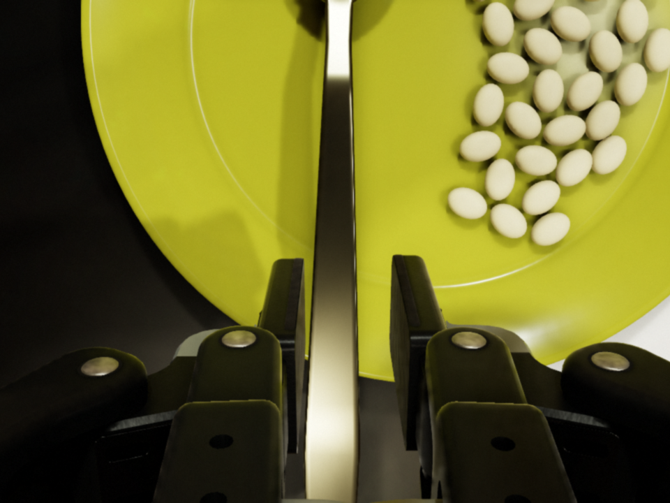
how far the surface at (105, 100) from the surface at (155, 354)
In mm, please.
78 millimetres

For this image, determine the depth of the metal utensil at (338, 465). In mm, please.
203 millimetres

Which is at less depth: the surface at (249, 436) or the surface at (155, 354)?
the surface at (249, 436)

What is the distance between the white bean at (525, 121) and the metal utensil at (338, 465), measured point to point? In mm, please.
111 millimetres

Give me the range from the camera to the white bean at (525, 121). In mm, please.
202 millimetres

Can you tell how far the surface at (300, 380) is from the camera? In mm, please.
129 millimetres

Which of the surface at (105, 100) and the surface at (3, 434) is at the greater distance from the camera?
the surface at (105, 100)

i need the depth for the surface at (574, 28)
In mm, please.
198 millimetres

